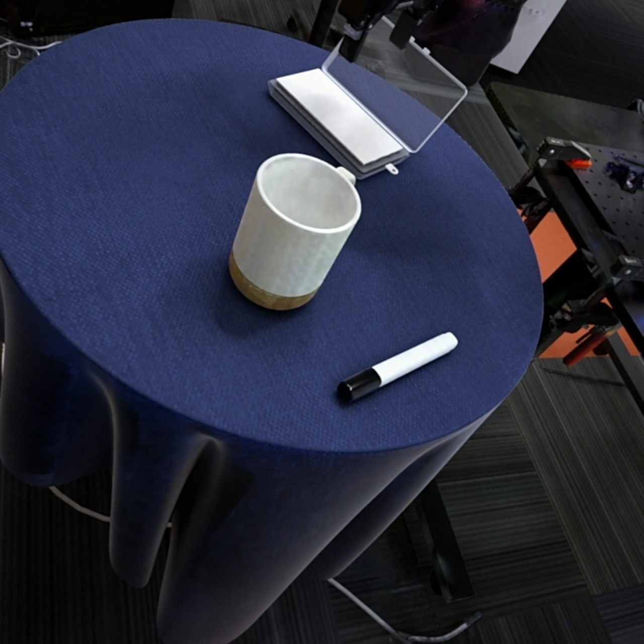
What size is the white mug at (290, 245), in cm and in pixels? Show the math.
Actual size ≈ 13.2 cm
Endpoints: (269, 308), (320, 160)
Size in the image = √((320 - 269)² + (308 - 160)²) = 157 px
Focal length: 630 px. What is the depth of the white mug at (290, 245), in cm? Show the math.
Distance from the camera = focal length × actual size / size in the image = 630 × 13.2 / 157 = 53.0 cm
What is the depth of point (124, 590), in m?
1.060
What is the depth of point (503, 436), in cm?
155.9
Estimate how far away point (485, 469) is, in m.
1.480
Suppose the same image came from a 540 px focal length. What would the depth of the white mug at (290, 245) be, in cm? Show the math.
Distance from the camera = focal length × actual size / size in the image = 540 × 13.2 / 157 = 45.4 cm
